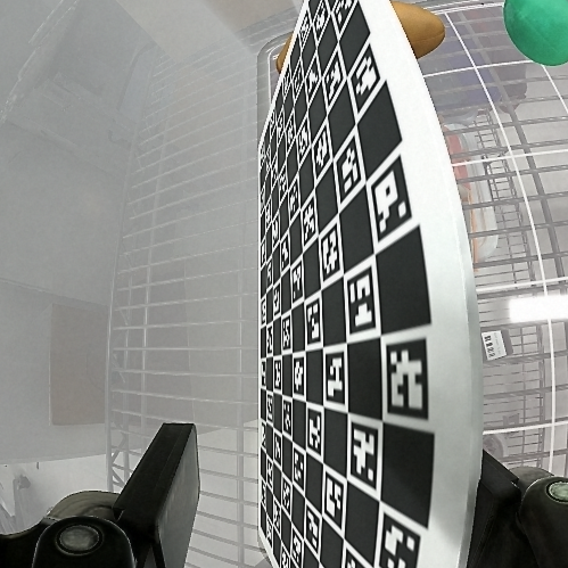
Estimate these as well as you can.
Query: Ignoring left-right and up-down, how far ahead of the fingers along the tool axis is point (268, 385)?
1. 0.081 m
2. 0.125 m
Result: 2. 0.125 m
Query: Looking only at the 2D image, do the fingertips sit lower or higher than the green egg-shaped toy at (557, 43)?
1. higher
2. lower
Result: 2. lower
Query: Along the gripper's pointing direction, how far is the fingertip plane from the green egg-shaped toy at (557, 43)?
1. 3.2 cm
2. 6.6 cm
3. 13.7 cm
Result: 2. 6.6 cm
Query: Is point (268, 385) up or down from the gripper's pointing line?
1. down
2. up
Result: 1. down
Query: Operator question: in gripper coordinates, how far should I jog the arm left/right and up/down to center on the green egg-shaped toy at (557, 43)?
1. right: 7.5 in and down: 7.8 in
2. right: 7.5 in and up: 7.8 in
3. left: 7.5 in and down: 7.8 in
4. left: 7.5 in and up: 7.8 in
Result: 2. right: 7.5 in and up: 7.8 in
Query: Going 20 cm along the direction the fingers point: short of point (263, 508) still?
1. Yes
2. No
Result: 2. No
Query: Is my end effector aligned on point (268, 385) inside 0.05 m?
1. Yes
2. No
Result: 1. Yes
